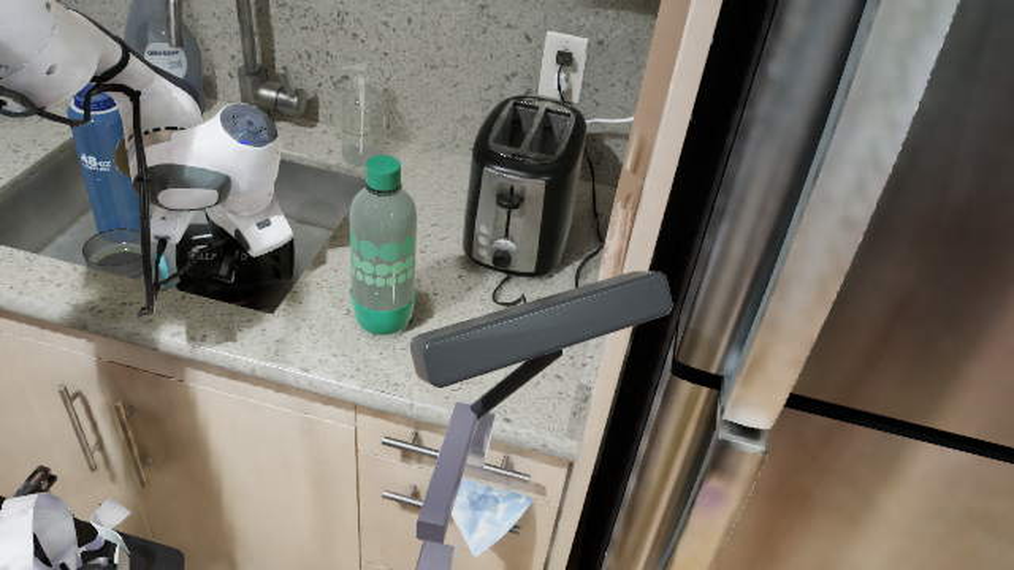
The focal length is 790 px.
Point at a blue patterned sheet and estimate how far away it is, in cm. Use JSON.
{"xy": [490, 518], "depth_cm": 109.5}
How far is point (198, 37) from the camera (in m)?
1.460
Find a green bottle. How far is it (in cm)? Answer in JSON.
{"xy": [382, 265], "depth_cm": 100.0}
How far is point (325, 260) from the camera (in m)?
1.200
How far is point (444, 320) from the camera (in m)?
1.126
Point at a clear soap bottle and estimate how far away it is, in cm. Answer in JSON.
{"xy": [365, 116], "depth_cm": 134.2}
